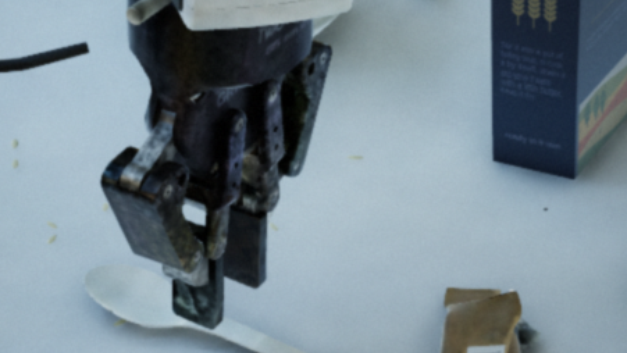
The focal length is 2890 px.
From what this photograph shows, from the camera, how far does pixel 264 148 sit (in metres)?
1.187

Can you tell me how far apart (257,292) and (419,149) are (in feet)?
0.461

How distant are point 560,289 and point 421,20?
0.259 meters

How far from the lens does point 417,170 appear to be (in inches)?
53.95

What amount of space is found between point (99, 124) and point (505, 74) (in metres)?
0.209

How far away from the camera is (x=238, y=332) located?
1.245 meters

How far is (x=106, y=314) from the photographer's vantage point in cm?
127.7

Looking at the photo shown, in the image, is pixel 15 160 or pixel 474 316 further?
pixel 15 160

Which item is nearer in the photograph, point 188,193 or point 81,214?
point 188,193

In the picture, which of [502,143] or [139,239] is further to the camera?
[502,143]

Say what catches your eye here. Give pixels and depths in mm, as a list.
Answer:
- white spoon (116, 292): 1280 mm
- brown wrapped bar (501, 332): 1215 mm

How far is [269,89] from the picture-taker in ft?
3.834

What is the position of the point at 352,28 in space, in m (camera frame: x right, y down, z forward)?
(0.020, -0.076, 1.492)

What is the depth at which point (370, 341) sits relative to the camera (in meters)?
1.252

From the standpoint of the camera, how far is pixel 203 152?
115.1cm

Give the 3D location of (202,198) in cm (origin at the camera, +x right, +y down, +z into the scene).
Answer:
(-4.5, 0.9, 117.1)

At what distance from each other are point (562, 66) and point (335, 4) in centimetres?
28.9

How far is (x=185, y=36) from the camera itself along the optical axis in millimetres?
1116
